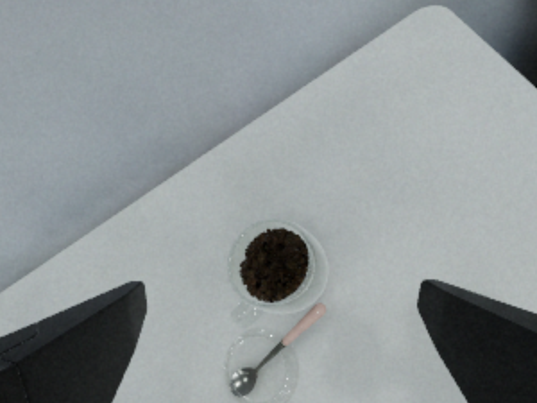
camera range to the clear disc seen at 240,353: 402mm
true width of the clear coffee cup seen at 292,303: 98mm
